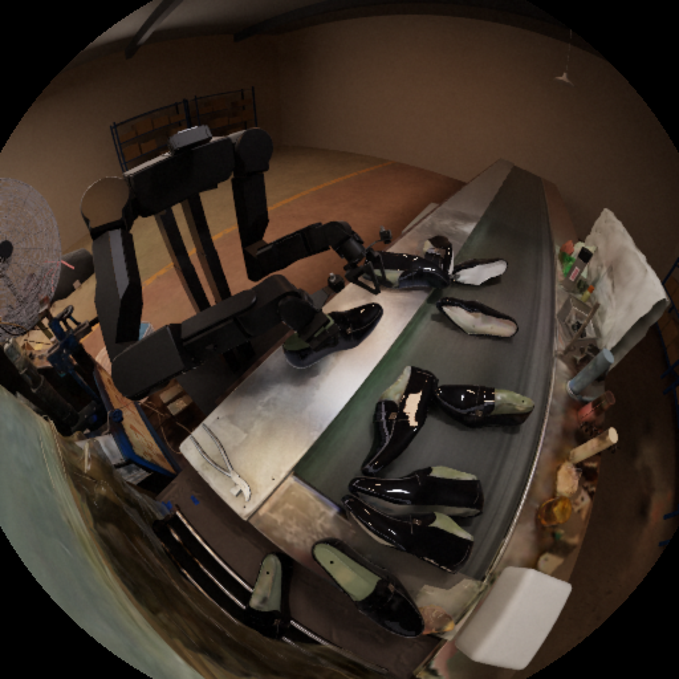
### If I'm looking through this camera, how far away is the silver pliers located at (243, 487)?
427 millimetres

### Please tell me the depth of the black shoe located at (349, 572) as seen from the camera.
298 millimetres

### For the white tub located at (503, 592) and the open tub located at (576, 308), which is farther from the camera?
the open tub

